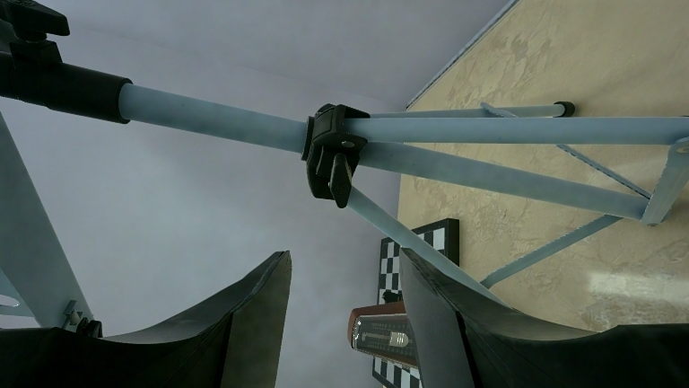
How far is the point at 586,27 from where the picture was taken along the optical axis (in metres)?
0.370

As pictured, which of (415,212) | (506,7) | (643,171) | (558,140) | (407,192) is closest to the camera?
(558,140)

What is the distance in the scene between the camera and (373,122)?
0.171m

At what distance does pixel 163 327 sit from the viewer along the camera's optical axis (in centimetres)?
7.3

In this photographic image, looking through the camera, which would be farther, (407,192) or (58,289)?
(407,192)

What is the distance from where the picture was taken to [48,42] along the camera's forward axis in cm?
15.7

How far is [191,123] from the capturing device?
0.175 m

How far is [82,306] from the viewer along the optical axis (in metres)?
0.241

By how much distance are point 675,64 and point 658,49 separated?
0.081 feet

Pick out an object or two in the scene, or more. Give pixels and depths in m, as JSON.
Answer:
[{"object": "light blue music stand", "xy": [86, 92], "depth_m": 0.160}, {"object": "brown wooden metronome", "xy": [398, 307], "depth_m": 0.392}]

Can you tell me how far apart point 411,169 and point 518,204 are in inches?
11.41

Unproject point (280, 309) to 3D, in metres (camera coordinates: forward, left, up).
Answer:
(0.129, 0.025, -0.046)

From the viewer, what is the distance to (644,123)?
14.4 cm

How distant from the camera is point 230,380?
7.6cm

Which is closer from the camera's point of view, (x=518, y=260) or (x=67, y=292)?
(x=67, y=292)

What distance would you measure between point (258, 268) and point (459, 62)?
0.642 meters

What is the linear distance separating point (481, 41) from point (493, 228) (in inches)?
13.26

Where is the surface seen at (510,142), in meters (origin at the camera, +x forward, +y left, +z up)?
(0.160, -0.081, 0.025)
